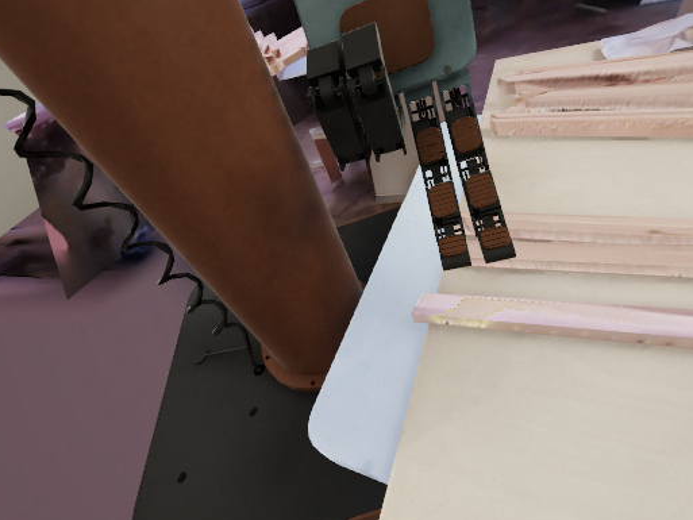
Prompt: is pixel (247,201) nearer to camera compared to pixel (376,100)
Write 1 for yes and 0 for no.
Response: 0

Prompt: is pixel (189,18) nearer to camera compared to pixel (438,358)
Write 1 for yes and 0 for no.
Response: 1

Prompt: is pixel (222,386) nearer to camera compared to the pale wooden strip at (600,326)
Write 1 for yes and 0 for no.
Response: 0

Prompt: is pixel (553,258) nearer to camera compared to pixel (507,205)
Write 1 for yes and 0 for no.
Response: 1

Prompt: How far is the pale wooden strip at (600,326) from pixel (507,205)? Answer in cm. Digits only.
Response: 15.9

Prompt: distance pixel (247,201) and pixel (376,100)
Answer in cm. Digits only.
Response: 13.1

